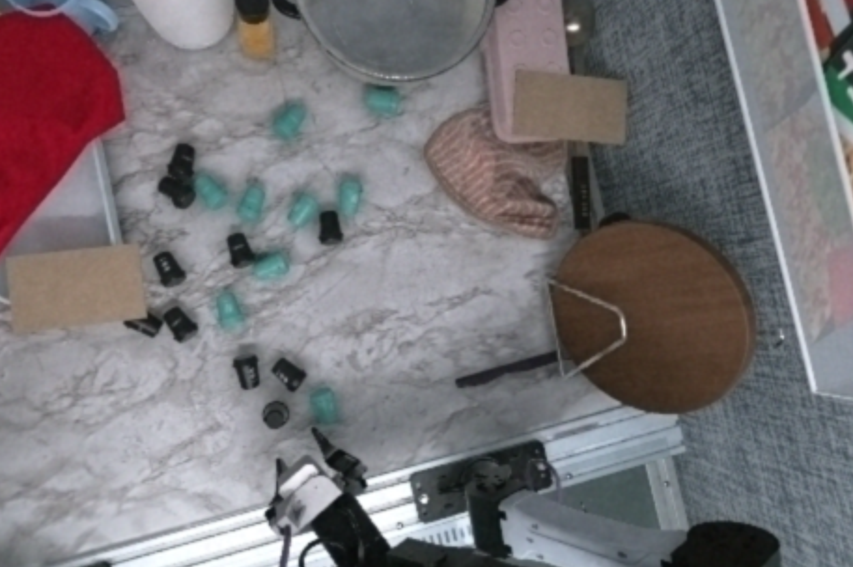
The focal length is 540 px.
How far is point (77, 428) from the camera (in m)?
0.71
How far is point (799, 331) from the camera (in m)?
0.46
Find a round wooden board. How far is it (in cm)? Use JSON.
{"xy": [691, 372], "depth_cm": 63.0}
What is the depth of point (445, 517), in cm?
74.9
